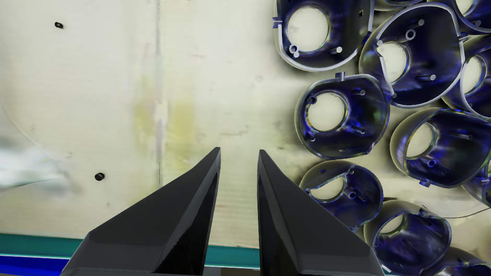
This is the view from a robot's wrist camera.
From the image, the width of the dark blue shell at pixel column 363, row 92 is estimated at 6.8 cm.
The distance between the lens and the dark blue shell at pixel column 363, row 92 is 15.0 cm.
